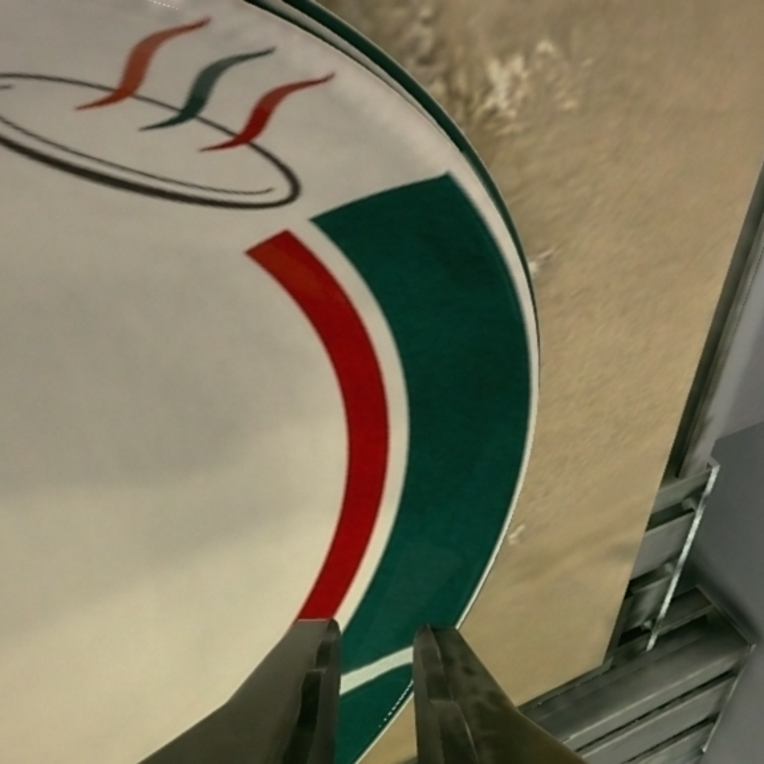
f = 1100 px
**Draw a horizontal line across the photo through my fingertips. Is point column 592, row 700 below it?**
Yes.

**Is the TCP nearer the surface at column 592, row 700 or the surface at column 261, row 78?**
The surface at column 261, row 78.

